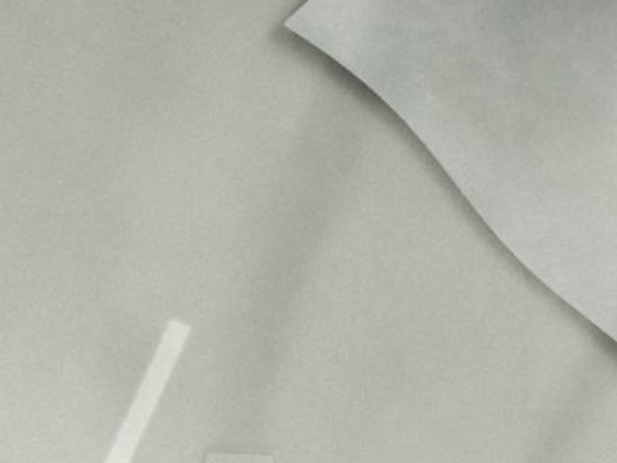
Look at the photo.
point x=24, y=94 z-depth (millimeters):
219
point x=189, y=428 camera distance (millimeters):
225
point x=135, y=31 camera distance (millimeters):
224
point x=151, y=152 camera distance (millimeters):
224
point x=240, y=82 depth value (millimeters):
228
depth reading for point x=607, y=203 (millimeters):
238
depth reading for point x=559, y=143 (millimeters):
237
